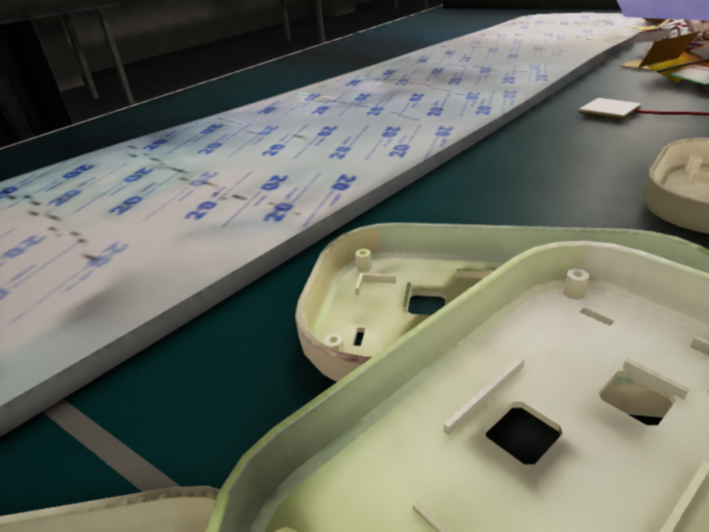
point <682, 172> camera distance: 17.5 centimeters
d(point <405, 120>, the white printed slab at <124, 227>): 13.5 centimeters
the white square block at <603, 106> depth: 23.5 centimeters
